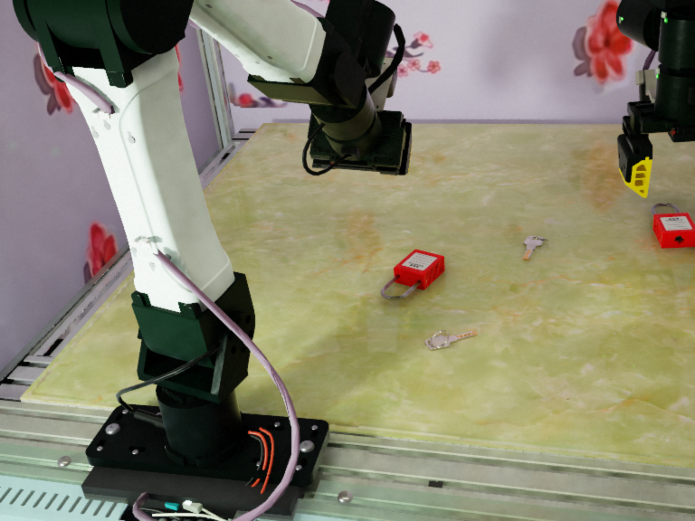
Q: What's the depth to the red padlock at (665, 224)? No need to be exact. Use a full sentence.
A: As far as I can tell, the red padlock at (665, 224) is 0.96 meters from the camera.
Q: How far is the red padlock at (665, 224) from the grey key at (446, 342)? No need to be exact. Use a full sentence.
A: The real-world distance between the red padlock at (665, 224) and the grey key at (446, 342) is approximately 0.31 meters.
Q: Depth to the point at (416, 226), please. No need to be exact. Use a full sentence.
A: The range from the camera to the point at (416, 226) is 1.05 meters.
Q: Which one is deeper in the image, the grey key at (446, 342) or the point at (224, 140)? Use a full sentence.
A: Given the point at (224, 140) and the grey key at (446, 342), the farther one from the lens is the point at (224, 140).
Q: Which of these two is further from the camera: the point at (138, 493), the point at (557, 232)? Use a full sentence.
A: Of the two, the point at (138, 493) and the point at (557, 232), the farther is the point at (557, 232).
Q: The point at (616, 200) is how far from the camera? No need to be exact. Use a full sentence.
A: Along the camera's viewing axis, the point at (616, 200) is 1.06 meters out.
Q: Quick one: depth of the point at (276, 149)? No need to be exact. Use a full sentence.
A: The z-distance from the camera to the point at (276, 149) is 1.31 meters.
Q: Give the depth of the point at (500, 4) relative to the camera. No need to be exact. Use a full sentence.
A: The image puts the point at (500, 4) at a depth of 1.26 meters.
